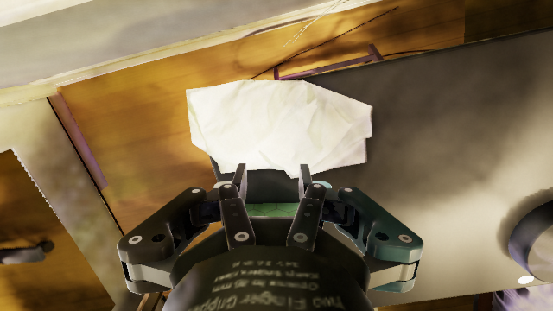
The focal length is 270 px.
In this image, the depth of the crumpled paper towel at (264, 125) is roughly 29.5 cm.
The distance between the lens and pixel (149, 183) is 108.8 cm.
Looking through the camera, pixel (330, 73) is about 28.8 cm away.
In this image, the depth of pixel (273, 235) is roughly 12.8 cm.
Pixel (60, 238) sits 89.7 cm from the camera.
